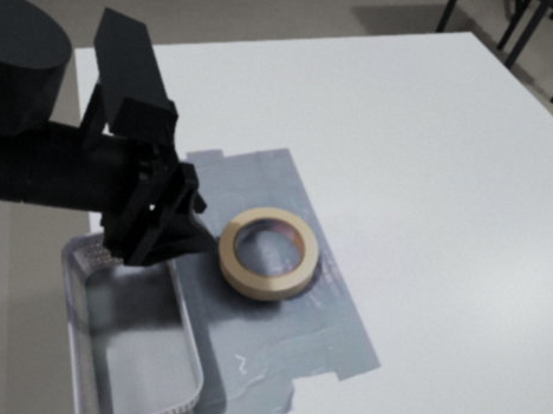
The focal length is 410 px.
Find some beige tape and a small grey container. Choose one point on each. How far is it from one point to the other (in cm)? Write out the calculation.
Beige tape: at (265, 219), depth ≈ 48.0 cm
Small grey container: at (145, 370), depth ≈ 38.2 cm
Offset in the image plane ≈ 17.5 cm
Depth offset = 48.0 - 38.2 = 9.8 cm
Straight-line distance = √(offset in the image plane² + depth offset²) = √(17.5² + 9.8²) = 20.1 cm
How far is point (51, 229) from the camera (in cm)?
129.5
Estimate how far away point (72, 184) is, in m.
0.264
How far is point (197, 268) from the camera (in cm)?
45.5
